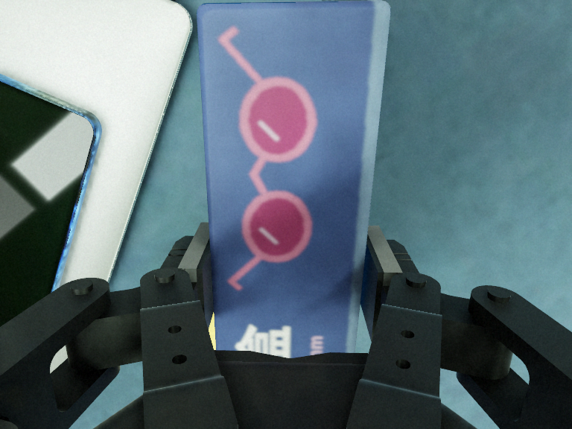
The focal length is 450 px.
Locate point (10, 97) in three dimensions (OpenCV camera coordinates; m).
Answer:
(-0.137, -0.058, 0.227)

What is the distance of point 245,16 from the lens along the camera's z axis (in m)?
0.109

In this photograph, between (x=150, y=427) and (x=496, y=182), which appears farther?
(x=496, y=182)

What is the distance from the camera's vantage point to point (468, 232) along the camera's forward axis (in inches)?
10.56

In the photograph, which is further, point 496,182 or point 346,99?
point 496,182

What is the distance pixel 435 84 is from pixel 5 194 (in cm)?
23.7

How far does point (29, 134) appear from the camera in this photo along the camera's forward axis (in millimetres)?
233

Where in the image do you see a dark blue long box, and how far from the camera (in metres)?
(305, 169), 0.122 metres

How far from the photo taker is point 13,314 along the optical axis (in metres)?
0.273

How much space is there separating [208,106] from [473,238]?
0.675 feet

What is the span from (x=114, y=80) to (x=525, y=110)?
21.6 centimetres

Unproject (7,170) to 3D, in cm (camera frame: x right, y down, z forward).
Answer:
(-14.8, -2.3, 24.1)

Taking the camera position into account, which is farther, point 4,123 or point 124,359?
point 4,123

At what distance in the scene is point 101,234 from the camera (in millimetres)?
265

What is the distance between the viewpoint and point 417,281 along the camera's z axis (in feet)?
0.365

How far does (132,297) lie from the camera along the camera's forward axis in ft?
0.375

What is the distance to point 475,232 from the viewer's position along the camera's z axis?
0.879ft

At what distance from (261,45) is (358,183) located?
0.143 ft
